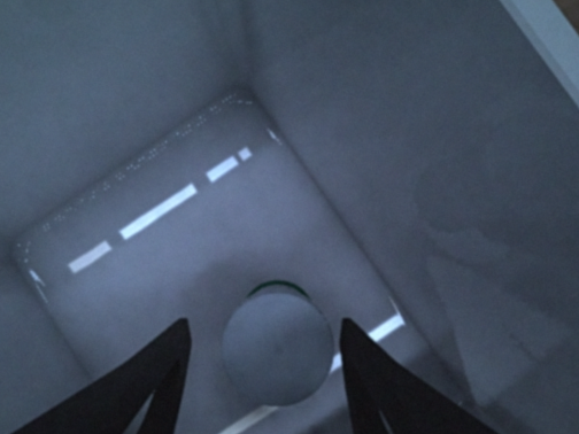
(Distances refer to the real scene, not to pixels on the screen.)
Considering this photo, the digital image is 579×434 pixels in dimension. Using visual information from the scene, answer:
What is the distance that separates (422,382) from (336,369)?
94 mm

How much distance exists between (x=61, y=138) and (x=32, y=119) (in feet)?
0.05

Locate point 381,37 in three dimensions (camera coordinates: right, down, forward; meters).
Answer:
(0.018, -0.035, 0.065)

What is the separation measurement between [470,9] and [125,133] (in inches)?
5.54

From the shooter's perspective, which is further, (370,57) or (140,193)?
(140,193)

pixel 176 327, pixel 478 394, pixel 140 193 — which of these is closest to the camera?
pixel 176 327

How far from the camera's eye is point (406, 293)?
14.4 centimetres

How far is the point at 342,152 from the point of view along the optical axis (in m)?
0.11

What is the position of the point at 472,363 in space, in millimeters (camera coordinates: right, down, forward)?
(72, 58, 123)

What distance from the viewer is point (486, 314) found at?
9.2cm

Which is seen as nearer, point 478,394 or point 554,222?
point 554,222

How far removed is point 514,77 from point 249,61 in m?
0.12

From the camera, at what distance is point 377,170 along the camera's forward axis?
9.9 cm

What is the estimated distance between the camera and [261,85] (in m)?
0.15

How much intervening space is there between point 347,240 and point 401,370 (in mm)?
90

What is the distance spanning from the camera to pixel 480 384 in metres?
0.13

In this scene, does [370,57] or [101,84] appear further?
[101,84]

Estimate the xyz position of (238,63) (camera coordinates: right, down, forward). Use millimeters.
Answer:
(-24, -70, 148)

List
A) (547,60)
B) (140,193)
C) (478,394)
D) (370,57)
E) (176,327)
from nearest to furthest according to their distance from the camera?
(547,60)
(370,57)
(176,327)
(478,394)
(140,193)

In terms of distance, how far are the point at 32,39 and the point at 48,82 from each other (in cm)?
1.5

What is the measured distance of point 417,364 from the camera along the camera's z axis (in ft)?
0.53

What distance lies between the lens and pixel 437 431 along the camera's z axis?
59 millimetres

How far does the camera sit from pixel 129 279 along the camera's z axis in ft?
0.53
